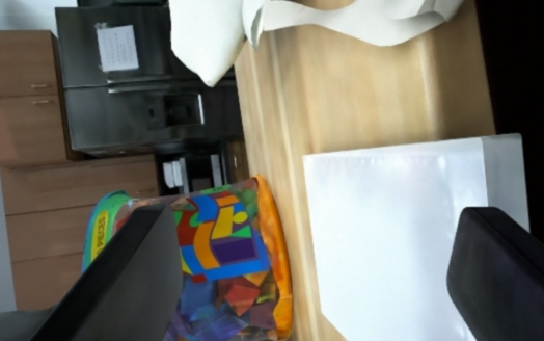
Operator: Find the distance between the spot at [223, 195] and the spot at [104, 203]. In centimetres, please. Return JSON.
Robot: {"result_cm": 18.4}
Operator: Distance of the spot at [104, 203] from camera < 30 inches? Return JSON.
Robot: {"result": true}
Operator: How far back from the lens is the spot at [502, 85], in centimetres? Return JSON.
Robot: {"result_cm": 21.0}
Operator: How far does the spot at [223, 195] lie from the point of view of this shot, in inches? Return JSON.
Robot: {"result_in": 23.1}
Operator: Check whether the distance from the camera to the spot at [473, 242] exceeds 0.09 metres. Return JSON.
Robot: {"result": false}
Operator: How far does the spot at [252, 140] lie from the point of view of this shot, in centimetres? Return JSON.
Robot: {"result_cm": 67.4}
